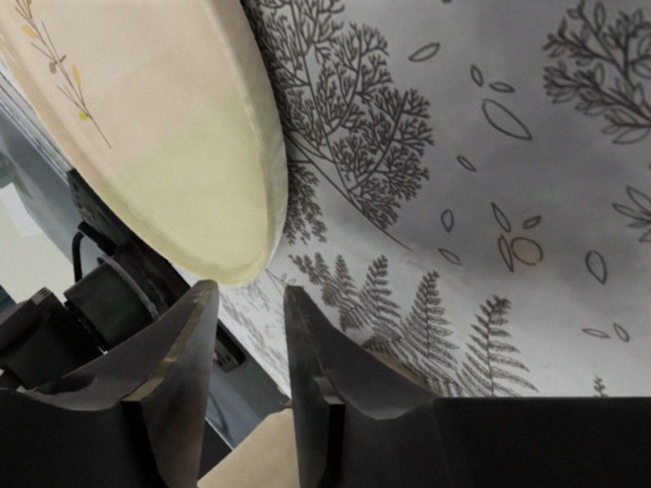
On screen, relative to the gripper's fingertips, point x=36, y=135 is higher.
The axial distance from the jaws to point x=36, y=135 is 0.255 m.
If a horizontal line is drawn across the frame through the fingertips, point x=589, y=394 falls below it.
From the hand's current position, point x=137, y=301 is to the left.
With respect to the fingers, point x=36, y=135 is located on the left.
